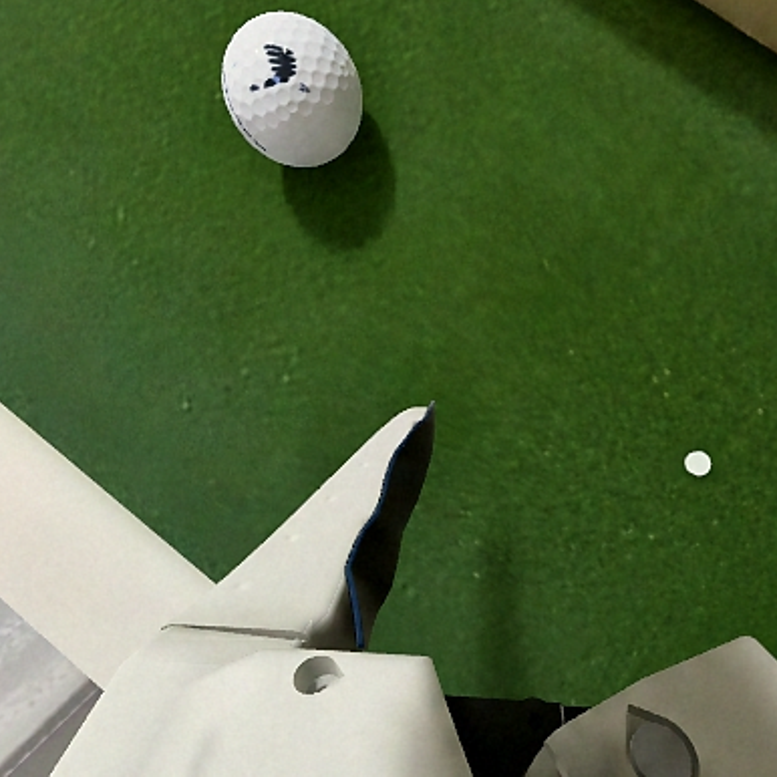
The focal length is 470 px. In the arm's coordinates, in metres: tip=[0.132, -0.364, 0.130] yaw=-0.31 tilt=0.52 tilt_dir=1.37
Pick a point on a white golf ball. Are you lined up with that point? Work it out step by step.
White golf ball: at (311, 119)
Spot straight below the gripper: (505, 395)
Error right in the picture ≈ -0.057 m
Error up in the picture ≈ 0.086 m
Picture right, in the arm's axes = (cos(yaw), sin(yaw)) = (cos(-0.31), sin(-0.31)) = (0.952, -0.305)
Picture up, in the arm's axes = (-sin(yaw), cos(yaw)) = (0.305, 0.952)
Move = error right × picture right + error up × picture up = -0.057 × (0.952, -0.305) + 0.086 × (0.305, 0.952) = (-0.028, 0.099) m
Target = tip + move = (0.132, -0.364) + (-0.028, 0.099) = (0.104, -0.265) m
Length of the move = √((-0.028)² + 0.099²) = 0.103 m
Lined up (within 0.02 m)? 0.103 ≥ 0.02, so no
